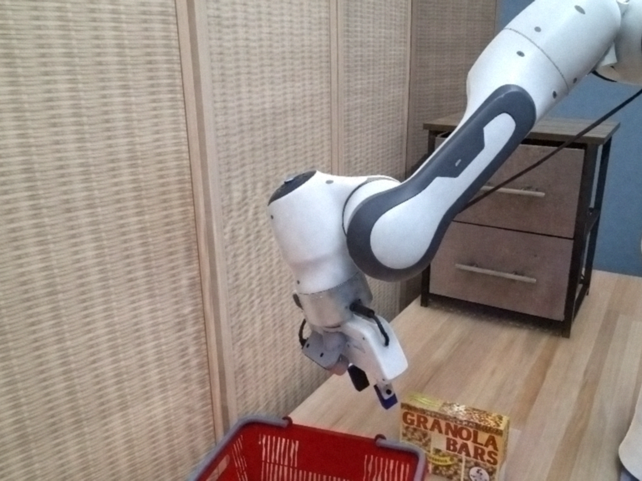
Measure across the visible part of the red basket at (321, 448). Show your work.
True span ~ 27.1 cm
Edge pixels: (215, 448), (419, 448)
Apparent span = 419 - 215 = 204 px
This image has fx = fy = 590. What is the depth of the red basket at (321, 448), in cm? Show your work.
Depth = focal length * true span / apparent span = 590 * 27.1 / 204 = 78.4 cm
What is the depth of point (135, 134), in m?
0.76
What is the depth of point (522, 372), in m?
1.24
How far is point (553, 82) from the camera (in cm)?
65.5
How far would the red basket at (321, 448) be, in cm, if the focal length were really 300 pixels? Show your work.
Depth = focal length * true span / apparent span = 300 * 27.1 / 204 = 39.9 cm
